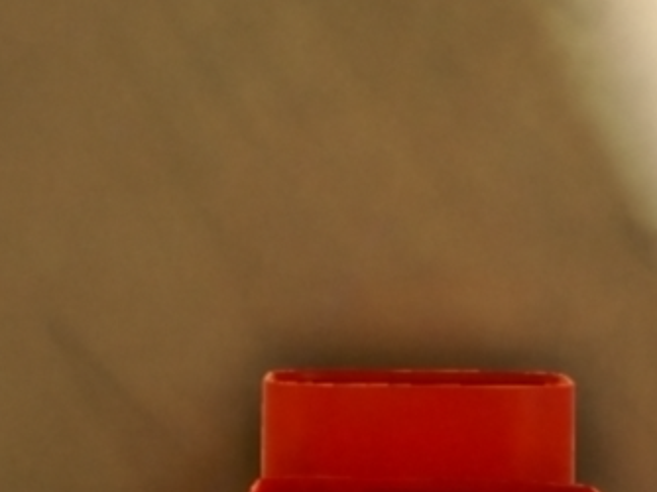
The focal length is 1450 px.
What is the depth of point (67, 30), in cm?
20.8
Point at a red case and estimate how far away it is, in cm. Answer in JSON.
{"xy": [311, 404], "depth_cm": 18.2}
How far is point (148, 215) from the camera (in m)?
0.207
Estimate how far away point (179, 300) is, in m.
0.207
